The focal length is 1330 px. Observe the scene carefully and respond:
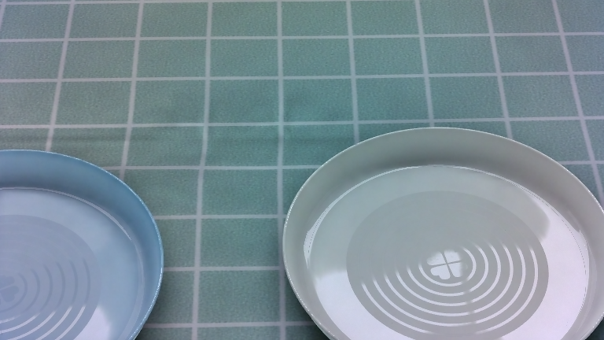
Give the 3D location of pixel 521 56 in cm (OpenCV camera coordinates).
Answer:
(14.4, -7.5, 87.3)

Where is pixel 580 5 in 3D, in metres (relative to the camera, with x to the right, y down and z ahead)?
(0.190, -0.112, 0.909)

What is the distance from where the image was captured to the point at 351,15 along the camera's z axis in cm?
90.2

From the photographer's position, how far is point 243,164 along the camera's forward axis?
802 mm

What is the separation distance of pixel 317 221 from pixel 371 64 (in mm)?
146

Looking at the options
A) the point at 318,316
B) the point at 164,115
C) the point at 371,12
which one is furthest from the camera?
the point at 371,12

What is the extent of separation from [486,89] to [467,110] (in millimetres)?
24

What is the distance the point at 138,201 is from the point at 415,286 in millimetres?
163

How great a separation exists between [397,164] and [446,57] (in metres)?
0.110

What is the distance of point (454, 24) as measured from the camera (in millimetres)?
895

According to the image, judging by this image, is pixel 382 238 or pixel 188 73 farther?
pixel 188 73

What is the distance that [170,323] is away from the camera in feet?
2.359

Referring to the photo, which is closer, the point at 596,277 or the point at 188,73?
the point at 596,277

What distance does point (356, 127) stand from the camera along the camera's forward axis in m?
0.826

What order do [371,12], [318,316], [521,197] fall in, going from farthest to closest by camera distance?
1. [371,12]
2. [521,197]
3. [318,316]

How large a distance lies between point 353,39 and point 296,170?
0.127 meters

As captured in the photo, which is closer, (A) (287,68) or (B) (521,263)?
(B) (521,263)

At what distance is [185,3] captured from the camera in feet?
2.987

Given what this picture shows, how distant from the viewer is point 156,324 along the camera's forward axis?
718mm

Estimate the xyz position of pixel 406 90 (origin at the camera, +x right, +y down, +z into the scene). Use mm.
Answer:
(67, -50, 849)

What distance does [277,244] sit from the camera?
0.759 metres

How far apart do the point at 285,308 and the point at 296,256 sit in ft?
0.104

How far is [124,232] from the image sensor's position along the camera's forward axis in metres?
0.759
